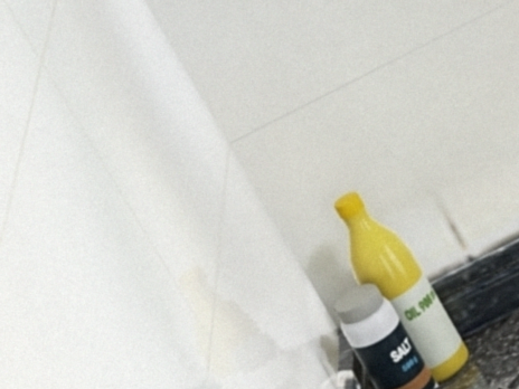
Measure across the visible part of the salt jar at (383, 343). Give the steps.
Physical size ≈ 6.1 cm
Edges: (358, 358), (406, 330)
Size in pixels = √((406 - 358)² + (358 - 330)²) = 56 px
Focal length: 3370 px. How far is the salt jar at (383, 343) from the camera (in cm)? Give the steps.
Depth = focal length × physical size / size in pixels = 3370 × 6.1 / 56 = 367.1 cm
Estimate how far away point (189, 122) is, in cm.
366.0
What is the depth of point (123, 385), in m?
3.006
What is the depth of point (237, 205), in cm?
370.3
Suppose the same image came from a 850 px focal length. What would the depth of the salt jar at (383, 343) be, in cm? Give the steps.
Depth = focal length × physical size / size in pixels = 850 × 6.1 / 56 = 92.6 cm
